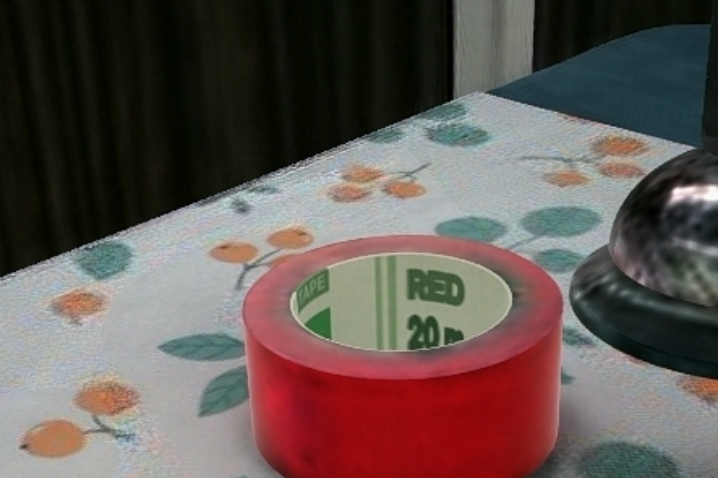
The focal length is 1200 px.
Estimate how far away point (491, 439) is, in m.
0.347
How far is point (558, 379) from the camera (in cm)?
36.8
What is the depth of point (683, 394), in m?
0.396
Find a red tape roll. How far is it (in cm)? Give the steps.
Location: (469, 341)
Opposite edges: (247, 371), (560, 371)
Apparent span = 560 - 247 = 313 px
Physical span ≈ 9.4 cm
Depth = focal length * physical span / apparent span = 1200 * 9.4 / 313 = 36.0 cm
